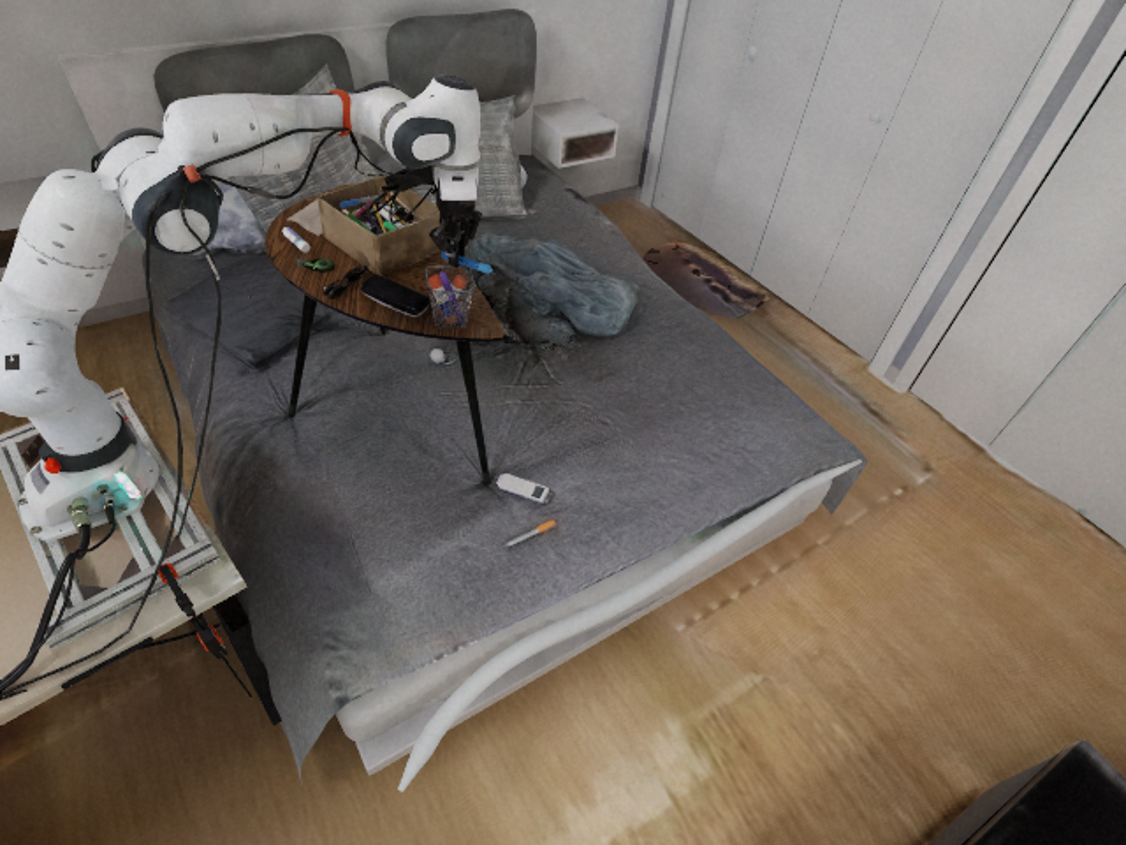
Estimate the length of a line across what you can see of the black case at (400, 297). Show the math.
Real span ≈ 15.5 cm
Edges: (364, 281), (425, 309)
Apparent span = √((425 − 364)² + (309 − 281)²) = 67 px
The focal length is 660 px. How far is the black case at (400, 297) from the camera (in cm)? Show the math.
Depth = focal length × real span ÷ apparent span = 660 × 15.5 ÷ 67 = 152.7 cm
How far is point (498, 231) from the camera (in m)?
2.535
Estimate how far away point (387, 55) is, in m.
2.413
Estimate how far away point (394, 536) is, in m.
1.614
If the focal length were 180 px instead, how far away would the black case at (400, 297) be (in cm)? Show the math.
Depth = focal length × real span ÷ apparent span = 180 × 15.5 ÷ 67 = 41.6 cm
